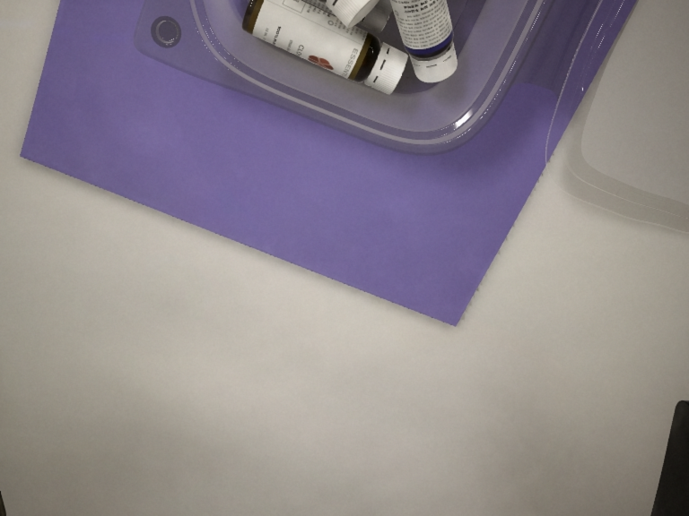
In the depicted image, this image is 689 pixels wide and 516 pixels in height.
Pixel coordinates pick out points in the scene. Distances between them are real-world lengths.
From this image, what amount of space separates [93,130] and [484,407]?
28.0 centimetres

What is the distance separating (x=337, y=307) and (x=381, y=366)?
0.048 meters

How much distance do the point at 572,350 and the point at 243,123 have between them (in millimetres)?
235

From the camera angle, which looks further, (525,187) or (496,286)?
(496,286)

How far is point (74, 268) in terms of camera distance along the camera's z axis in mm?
397

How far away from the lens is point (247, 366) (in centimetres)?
42.2

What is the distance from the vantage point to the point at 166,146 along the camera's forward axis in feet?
1.205

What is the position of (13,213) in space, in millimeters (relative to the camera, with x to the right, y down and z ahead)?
(-184, -25, 384)

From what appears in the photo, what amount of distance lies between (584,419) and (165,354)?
0.263 meters

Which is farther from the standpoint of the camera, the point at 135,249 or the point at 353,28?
the point at 135,249

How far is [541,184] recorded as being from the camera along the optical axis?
1.242 feet

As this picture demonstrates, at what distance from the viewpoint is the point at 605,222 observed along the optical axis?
38.7 centimetres

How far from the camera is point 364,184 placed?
0.376 m

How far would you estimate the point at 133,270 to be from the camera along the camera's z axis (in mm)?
397

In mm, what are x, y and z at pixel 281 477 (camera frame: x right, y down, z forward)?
(-41, 143, 453)

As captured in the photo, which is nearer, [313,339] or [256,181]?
[256,181]

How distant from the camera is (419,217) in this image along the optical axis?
1.255 ft
